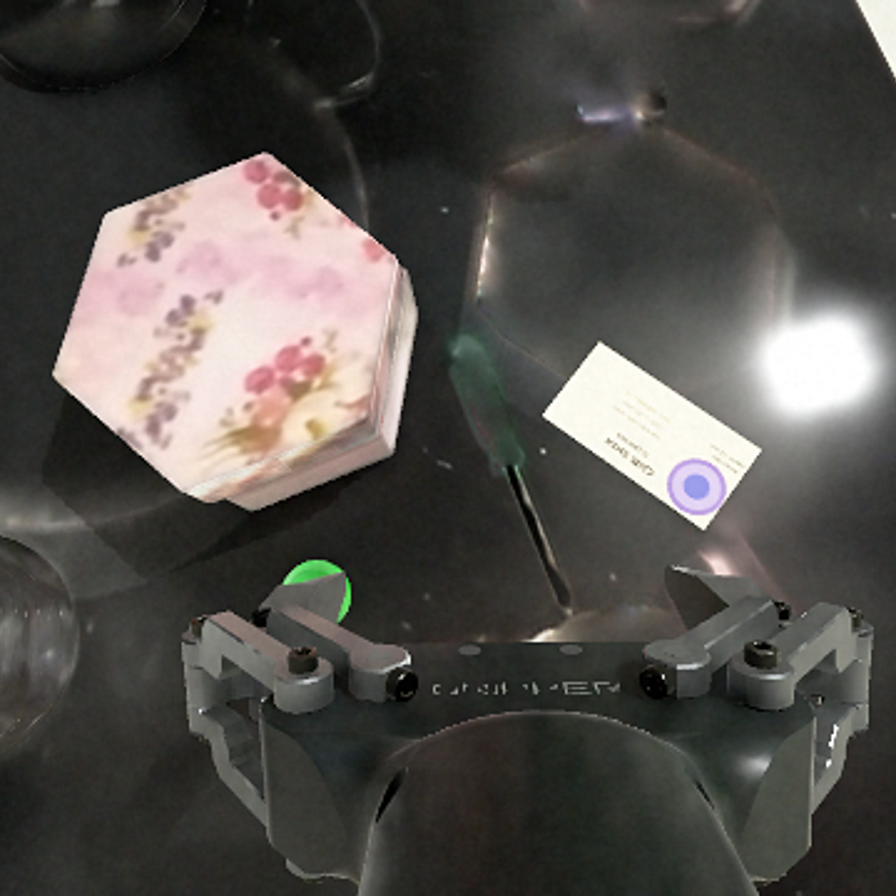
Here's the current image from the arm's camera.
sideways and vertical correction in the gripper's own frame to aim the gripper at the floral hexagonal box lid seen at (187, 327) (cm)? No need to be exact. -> left 13 cm and up 8 cm
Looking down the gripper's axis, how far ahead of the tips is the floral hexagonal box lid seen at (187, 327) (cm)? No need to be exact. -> ~6 cm
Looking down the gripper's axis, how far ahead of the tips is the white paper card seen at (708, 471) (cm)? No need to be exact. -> ~11 cm
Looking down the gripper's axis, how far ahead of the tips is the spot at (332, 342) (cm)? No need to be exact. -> ~6 cm
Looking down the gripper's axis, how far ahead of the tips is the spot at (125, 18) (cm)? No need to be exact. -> ~20 cm
